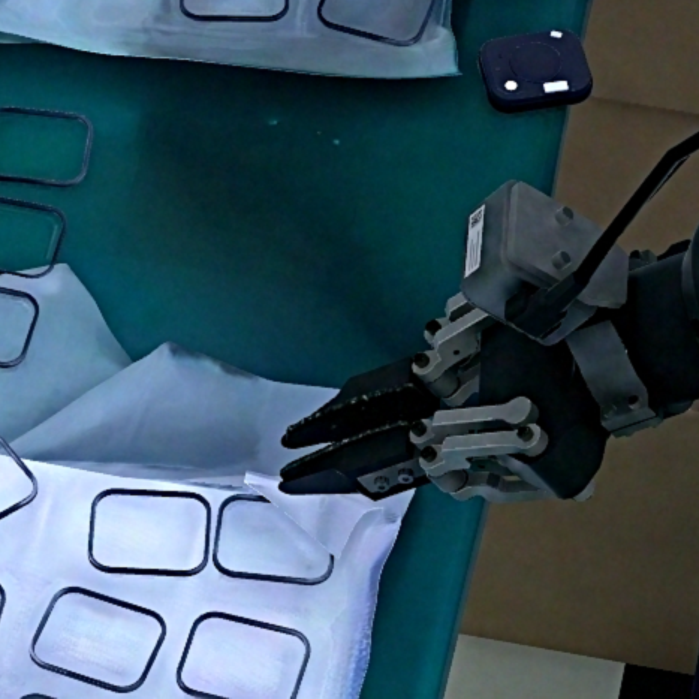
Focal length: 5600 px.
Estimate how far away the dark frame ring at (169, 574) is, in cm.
200.7
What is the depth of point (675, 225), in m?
2.663
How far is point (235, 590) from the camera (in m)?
2.001
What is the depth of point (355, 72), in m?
2.194
